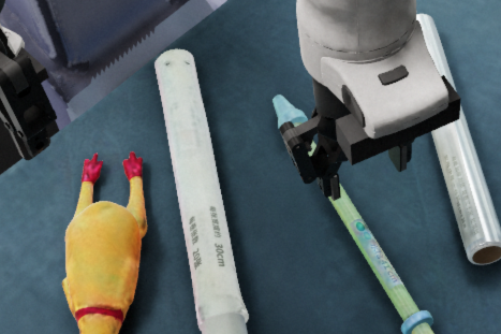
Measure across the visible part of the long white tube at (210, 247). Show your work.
Real span ≈ 4.1 cm
Edges: (187, 252), (230, 243)
Apparent span = sqrt((230 - 187)^2 + (252 - 243)^2) = 44 px
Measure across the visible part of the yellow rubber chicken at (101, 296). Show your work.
Real span ≈ 6.6 cm
Edges: (64, 290), (131, 301)
Apparent span = sqrt((131 - 64)^2 + (301 - 290)^2) = 68 px
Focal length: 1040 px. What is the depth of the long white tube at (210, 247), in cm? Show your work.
Distance = focal length * real span / apparent span = 1040 * 4.1 / 44 = 96.9 cm
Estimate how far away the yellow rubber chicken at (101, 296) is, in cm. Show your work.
Distance = focal length * real span / apparent span = 1040 * 6.6 / 68 = 100.9 cm
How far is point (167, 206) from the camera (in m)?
1.058
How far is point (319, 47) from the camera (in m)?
0.745
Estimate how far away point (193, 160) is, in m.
1.049
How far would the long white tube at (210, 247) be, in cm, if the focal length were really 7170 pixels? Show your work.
Distance = focal length * real span / apparent span = 7170 * 4.1 / 44 = 668.1 cm
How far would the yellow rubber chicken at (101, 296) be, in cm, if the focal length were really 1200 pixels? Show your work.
Distance = focal length * real span / apparent span = 1200 * 6.6 / 68 = 116.5 cm
